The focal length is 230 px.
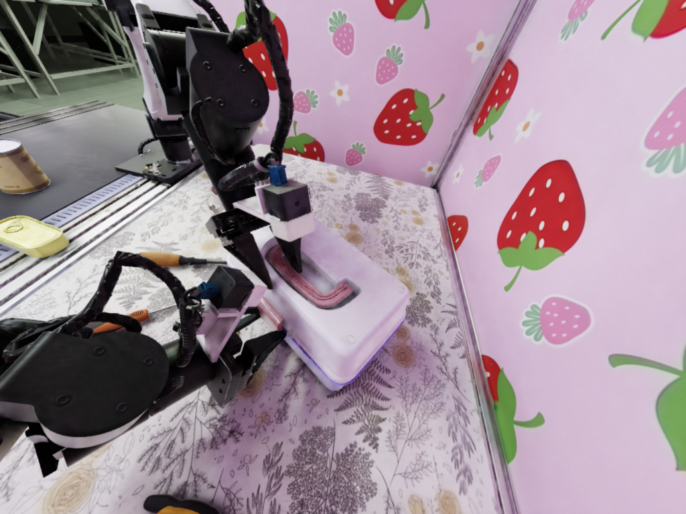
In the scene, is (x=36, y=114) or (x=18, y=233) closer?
(x=18, y=233)

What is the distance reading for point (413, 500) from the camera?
270mm

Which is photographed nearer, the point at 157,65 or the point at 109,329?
the point at 157,65

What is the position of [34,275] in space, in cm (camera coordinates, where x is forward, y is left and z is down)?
(37.9, 49.9, 3.0)

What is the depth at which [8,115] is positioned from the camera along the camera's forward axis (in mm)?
708

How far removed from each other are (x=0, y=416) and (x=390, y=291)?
1.050 ft

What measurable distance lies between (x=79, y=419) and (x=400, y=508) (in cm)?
31.5

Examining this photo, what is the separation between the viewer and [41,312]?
0.344m

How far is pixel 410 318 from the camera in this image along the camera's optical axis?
0.441 m

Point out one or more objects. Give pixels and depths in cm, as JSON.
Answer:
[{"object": "screwdriver", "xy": [160, 258], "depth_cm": 41.5}, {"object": "yellow sardine tin", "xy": [37, 240], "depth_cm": 39.7}]

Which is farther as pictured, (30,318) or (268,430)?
(30,318)

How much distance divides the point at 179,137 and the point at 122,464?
2.156 ft

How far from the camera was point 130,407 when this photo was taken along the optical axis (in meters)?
0.139

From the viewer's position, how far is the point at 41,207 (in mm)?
478

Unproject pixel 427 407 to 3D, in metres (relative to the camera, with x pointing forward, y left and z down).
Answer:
(0.340, -0.122, 0.218)

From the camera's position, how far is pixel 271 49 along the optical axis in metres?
0.138

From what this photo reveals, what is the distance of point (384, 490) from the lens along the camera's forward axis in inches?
10.68

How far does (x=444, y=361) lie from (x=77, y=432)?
1.374 feet
